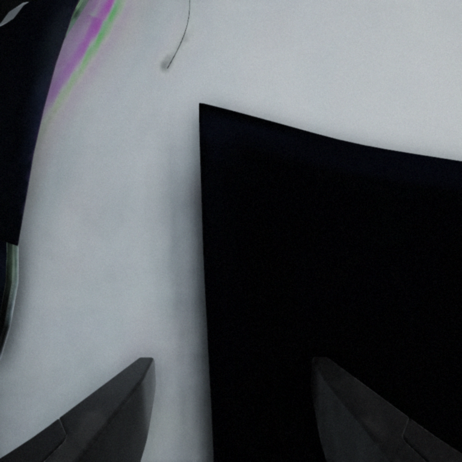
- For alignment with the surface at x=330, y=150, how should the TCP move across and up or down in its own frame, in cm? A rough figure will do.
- Shift 4 cm to the right and 6 cm up.
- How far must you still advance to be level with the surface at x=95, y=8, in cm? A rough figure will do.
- Approximately 8 cm.
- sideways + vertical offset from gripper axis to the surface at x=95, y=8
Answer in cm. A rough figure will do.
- The alignment correction needed for the surface at x=95, y=8 in the gripper frame is 5 cm to the left and 11 cm up.
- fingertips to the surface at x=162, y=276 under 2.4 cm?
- no
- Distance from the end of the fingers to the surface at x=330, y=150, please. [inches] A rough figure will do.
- About 3 in from the surface at x=330, y=150.
